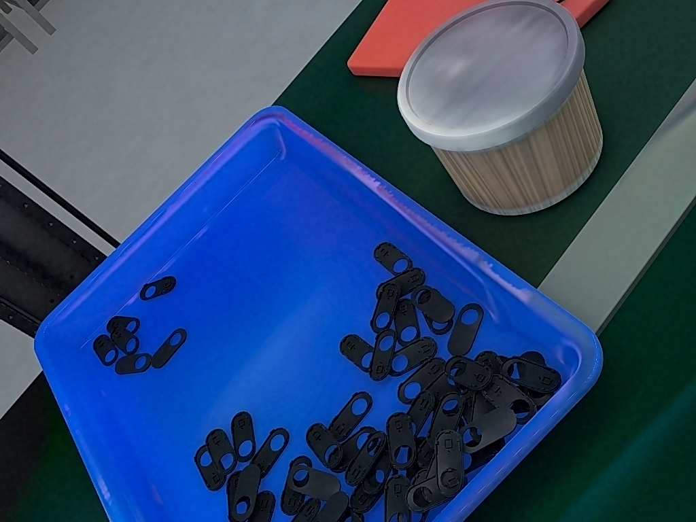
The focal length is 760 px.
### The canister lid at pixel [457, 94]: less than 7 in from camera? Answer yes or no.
no

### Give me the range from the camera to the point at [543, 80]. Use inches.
About 15 in.

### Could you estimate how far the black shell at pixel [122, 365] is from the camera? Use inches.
It's about 21 in away.

